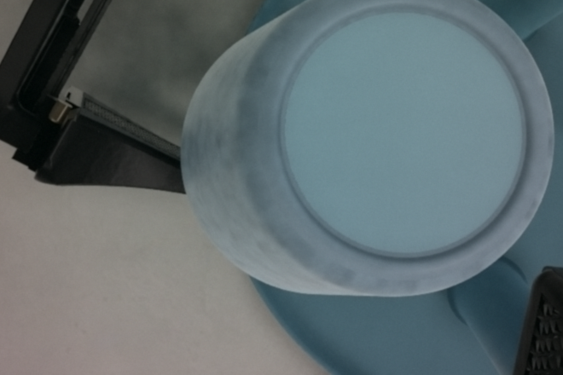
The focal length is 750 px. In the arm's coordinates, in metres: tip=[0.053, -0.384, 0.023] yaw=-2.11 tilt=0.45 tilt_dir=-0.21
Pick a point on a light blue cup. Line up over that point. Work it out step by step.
Light blue cup: at (349, 179)
Where the gripper would land: (250, 242)
Error right in the picture ≈ 0.020 m
Error up in the picture ≈ 0.015 m
Picture right, in the arm's axes = (cos(yaw), sin(yaw)) = (cos(-2.11), sin(-2.11)) = (-0.513, -0.858)
Picture up, in the arm's axes = (-sin(yaw), cos(yaw)) = (0.858, -0.513)
Move = error right × picture right + error up × picture up = 0.020 × (-0.513, -0.858) + 0.015 × (0.858, -0.513) = (0.003, -0.025) m
New position = tip + move = (0.053, -0.384) + (0.003, -0.025) = (0.056, -0.409) m
Distance to move = √(0.003² + (-0.025)²) = 0.025 m
Lined up already (within 0.02 m)? 0.025 ≥ 0.02, so no
